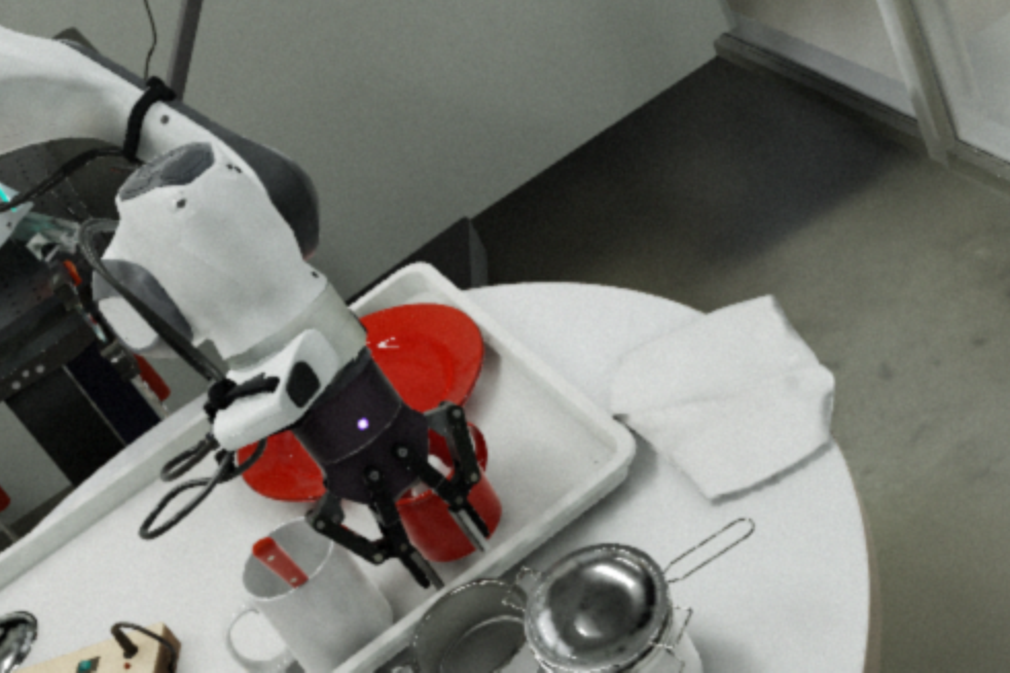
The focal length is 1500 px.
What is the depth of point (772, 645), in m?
1.00
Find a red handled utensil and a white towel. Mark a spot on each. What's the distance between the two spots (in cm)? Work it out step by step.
Red handled utensil: at (276, 558), depth ~ 105.4 cm
White towel: at (762, 385), depth ~ 118.1 cm
Gap across the image ~ 38.3 cm
Depth gap = 118.1 - 105.4 = 12.7 cm
Total distance = sqrt(gap across the image**2 + depth gap**2) = sqrt(38.3**2 + 12.7**2) = 40.4 cm
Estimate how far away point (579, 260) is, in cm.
282.7
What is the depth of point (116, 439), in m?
1.67
